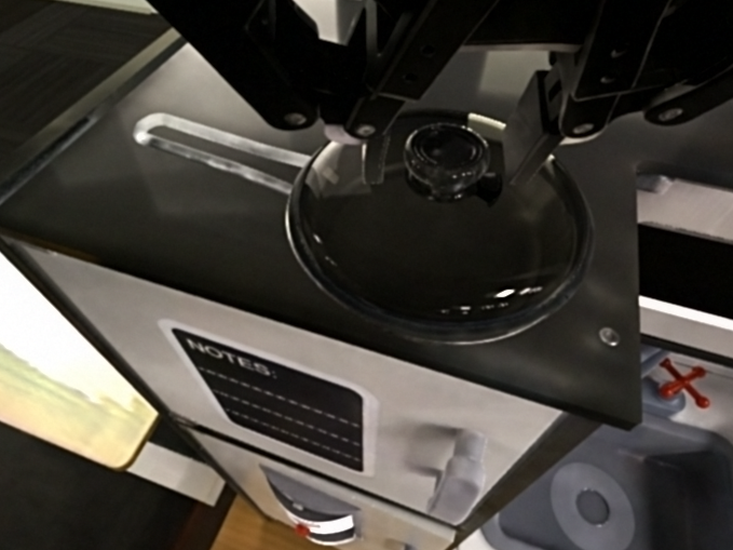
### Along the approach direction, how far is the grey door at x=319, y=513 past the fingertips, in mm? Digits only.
349

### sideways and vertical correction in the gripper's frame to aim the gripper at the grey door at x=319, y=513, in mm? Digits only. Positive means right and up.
[-71, -212]

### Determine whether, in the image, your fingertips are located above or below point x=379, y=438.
above

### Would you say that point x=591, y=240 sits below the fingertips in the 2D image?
yes

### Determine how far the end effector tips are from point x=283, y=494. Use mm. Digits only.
420

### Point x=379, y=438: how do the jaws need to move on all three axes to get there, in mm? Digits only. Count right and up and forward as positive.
[-19, -115, 145]

